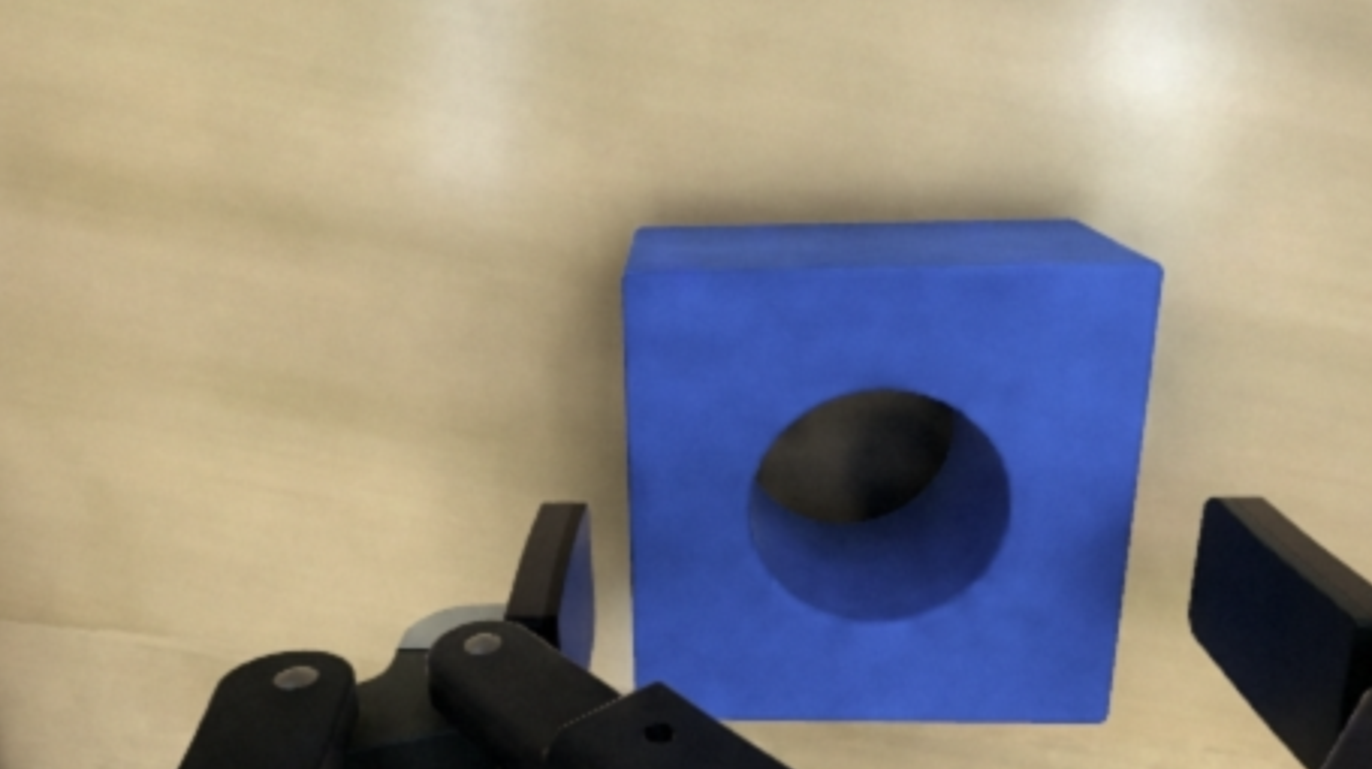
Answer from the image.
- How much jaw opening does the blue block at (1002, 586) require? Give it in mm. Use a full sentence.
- In reality, the blue block at (1002, 586) is 74 mm wide.
